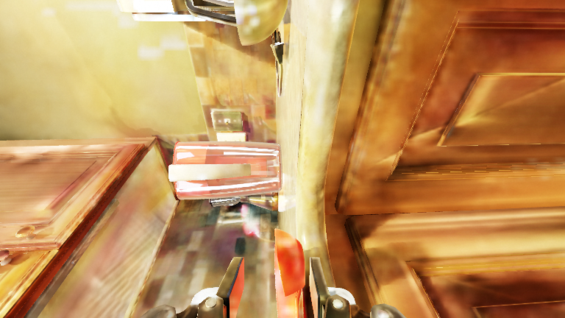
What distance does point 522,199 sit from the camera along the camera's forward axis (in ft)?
0.918

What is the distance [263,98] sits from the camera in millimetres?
825

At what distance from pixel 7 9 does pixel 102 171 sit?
1.734 ft

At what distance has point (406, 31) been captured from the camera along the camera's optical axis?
0.152 metres

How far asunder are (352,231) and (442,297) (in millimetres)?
101

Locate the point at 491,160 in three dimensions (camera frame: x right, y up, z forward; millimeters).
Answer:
(245, -2, 251)

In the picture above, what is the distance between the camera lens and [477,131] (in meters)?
0.212

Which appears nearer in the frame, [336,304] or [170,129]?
[336,304]

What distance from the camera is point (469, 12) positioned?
14.9 cm

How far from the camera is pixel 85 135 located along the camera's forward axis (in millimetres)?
882

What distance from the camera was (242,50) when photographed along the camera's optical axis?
0.721 metres

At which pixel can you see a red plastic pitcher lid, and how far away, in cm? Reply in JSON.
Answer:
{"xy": [285, 298], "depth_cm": 17.2}

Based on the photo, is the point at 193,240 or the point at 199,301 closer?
the point at 199,301

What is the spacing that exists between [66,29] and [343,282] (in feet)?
3.293

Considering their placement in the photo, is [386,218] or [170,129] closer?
[386,218]

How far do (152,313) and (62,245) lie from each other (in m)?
0.623

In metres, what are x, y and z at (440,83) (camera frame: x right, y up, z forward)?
(0.139, 0.066, 0.189)

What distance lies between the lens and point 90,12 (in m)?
0.640
